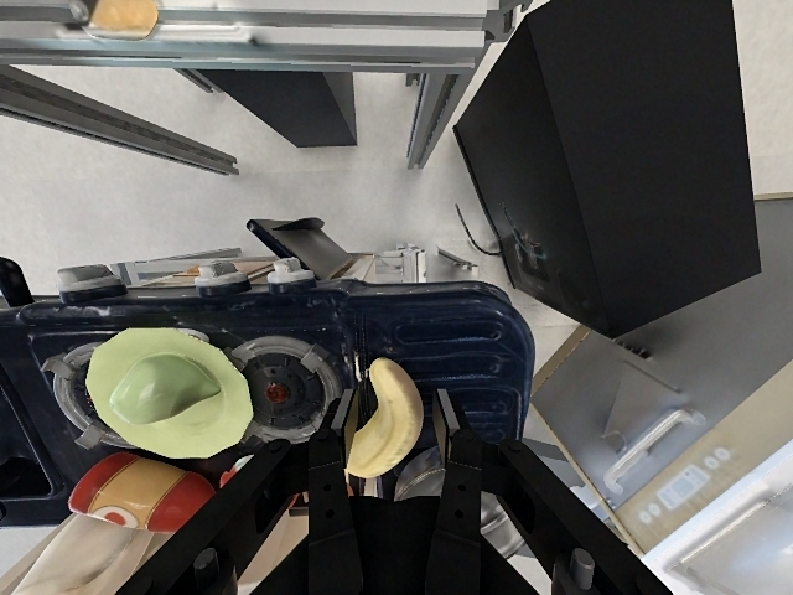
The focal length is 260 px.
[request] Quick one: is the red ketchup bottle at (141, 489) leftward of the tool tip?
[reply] yes
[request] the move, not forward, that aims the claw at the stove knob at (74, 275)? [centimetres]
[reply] 20.3 centimetres left and 7.5 centimetres up, roughly.
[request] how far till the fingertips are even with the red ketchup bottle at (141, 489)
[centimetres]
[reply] 0.6 centimetres ahead.
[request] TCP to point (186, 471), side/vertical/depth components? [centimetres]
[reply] Point (186, 471) is 15.6 centimetres left, 7.2 centimetres down and 2.7 centimetres forward.
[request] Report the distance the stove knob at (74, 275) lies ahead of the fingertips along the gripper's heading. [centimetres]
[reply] 2.7 centimetres in the pointing direction.
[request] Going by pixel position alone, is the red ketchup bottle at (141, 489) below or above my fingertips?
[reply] In the photo, the red ketchup bottle at (141, 489) is below the fingertips.
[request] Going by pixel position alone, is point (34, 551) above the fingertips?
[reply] No.
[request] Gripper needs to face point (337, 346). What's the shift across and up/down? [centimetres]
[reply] That's 3.8 centimetres left and 2.9 centimetres up.
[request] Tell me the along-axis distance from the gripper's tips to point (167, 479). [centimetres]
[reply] Point (167, 479) is 1.6 centimetres ahead.
